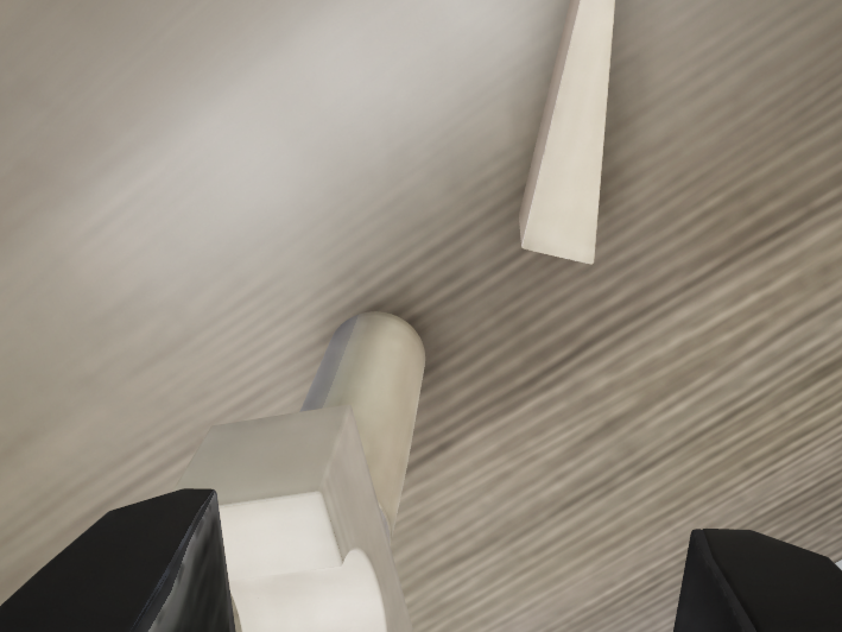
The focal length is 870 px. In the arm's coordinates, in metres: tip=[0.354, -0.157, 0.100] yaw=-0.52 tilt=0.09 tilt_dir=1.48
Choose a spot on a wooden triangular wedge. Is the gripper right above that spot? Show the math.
Wooden triangular wedge: pixel (574, 164)
Spot straight below the gripper: (477, 209)
Gap right in the image ≈ 0.024 m
Gap up in the image ≈ 0.019 m
Image right, in the arm's axes = (cos(yaw), sin(yaw)) = (cos(-0.52), sin(-0.52)) = (0.868, -0.497)
Image up, in the arm's axes = (-sin(yaw), cos(yaw)) = (0.497, 0.868)
Move = gap right · image right + gap up · image up = 0.024 · (0.868, -0.497) + 0.019 · (0.497, 0.868) = (0.030, 0.005) m
Goal = tip + move = (0.354, -0.157) + (0.030, 0.005) = (0.384, -0.152) m
Length of the move = √(0.030² + 0.005²) = 0.030 m
Lined up (within 0.02 m)? 0.030 ≥ 0.02, so no
